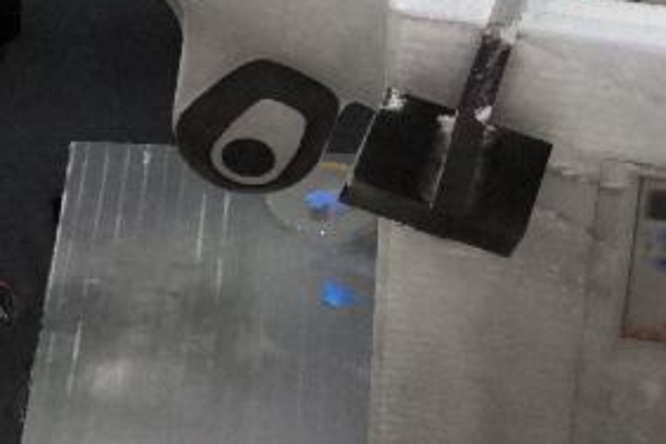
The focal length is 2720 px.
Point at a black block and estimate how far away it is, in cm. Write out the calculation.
Position in the image: (395, 178)
Edge pixels: (378, 216), (420, 99)
Apparent span = √((420 - 378)² + (216 - 99)²) = 124 px
Real span ≈ 7.2 cm
Distance from the camera = focal length · real span / apparent span = 2720 · 7.2 / 124 = 157.9 cm
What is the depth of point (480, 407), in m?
1.642
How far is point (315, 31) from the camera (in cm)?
157.6
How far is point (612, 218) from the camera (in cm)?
154.4
